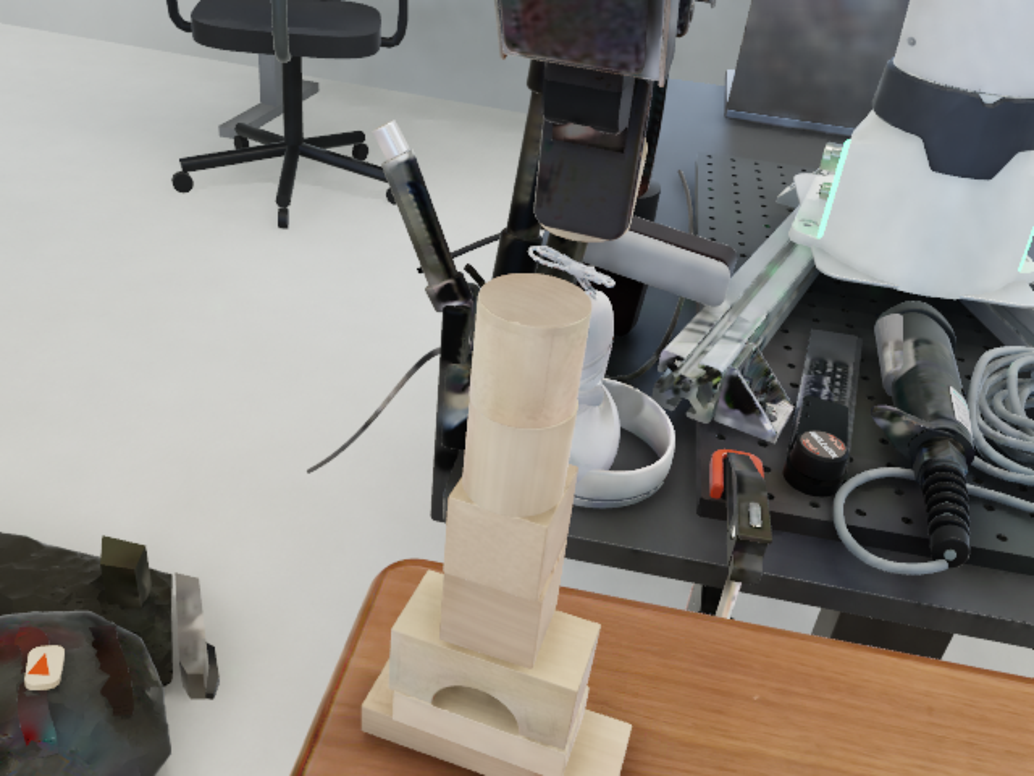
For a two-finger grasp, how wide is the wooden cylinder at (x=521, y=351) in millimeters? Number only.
28
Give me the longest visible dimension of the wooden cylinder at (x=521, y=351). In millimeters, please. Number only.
41
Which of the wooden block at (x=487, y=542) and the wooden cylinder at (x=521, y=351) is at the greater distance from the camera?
wooden block
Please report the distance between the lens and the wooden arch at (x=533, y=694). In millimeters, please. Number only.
285
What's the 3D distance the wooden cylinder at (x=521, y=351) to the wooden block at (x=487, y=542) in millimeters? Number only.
65
